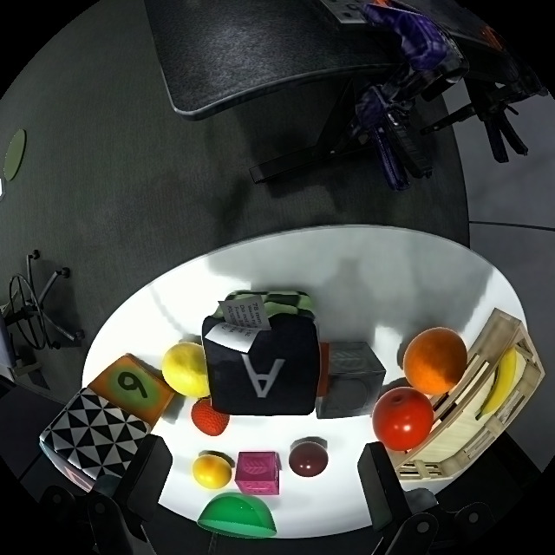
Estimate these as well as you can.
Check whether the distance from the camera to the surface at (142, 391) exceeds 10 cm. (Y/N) Y
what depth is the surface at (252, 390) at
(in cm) Approx. 13.9 cm
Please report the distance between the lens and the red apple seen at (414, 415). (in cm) Approx. 17.0 cm
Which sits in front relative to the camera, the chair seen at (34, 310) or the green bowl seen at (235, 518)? The green bowl
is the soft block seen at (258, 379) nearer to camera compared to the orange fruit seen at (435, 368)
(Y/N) Y
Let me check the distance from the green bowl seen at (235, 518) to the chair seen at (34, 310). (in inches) Approx. 62.1 in
